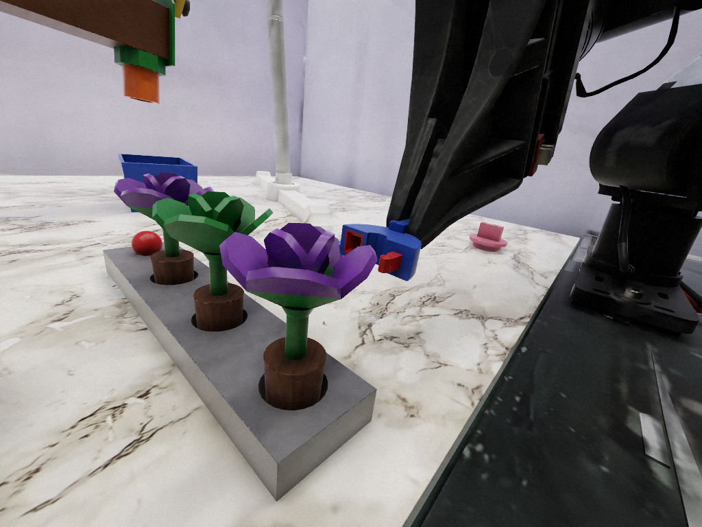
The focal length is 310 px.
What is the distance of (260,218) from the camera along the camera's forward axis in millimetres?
127

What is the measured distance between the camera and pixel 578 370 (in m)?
0.168

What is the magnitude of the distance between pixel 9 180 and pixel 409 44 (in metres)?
0.754

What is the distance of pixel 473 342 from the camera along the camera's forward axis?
184mm

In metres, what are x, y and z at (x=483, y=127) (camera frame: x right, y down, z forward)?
(0.066, -0.067, 0.155)

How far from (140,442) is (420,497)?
0.307 feet

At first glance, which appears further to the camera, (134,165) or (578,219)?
(578,219)

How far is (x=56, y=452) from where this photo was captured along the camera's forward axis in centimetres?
9.8

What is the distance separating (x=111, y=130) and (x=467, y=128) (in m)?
0.713

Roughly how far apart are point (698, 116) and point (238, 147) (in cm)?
81.0

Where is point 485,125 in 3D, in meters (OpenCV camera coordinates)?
(0.067, -0.068, 0.156)

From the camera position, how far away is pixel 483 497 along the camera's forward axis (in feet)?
0.325

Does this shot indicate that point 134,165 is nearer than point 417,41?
No

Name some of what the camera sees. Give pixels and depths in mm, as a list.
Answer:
- green toy plant (208, 230): 115 mm
- cap (493, 241): 375 mm
- purple toy plant (309, 263): 87 mm
- ball (147, 246): 206 mm

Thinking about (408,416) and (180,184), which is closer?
(408,416)

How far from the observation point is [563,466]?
11.2 centimetres

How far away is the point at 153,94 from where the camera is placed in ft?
1.186

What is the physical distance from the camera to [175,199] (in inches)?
6.65
